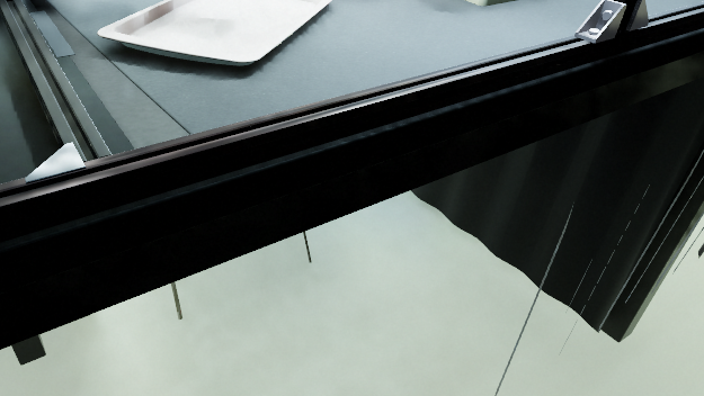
what is distance of the spot at x=687, y=210 to the camera
Answer:
The z-distance from the camera to the spot at x=687, y=210 is 1012 mm.
Between the spot at x=394, y=133 and the rectangular tray at x=220, y=27, which is further from where the shot was taken?
Answer:
In terms of distance to the camera, between the rectangular tray at x=220, y=27 and the spot at x=394, y=133 the larger belongs to the rectangular tray at x=220, y=27.
distance from camera to the spot at x=529, y=25?
Answer:
From the lens, the spot at x=529, y=25 is about 546 mm away.
Quick sanity check: the spot at x=520, y=167 more than 600 mm out from the camera?
Answer:
Yes
Along the viewing direction, how far away is the spot at x=332, y=33?
Answer:
The camera sees the spot at x=332, y=33 at a depth of 492 mm.
Depth of the spot at x=292, y=70 from the viewer?
Answer:
The distance from the camera to the spot at x=292, y=70 is 415 mm.
i need the depth for the spot at x=642, y=280
Answer:
The spot at x=642, y=280 appears at a camera distance of 1125 mm.
Please estimate how far the rectangular tray at x=220, y=27 lies from the spot at x=687, y=210.
Answer:
Going straight from the rectangular tray at x=220, y=27 to the spot at x=687, y=210 covers 923 mm.
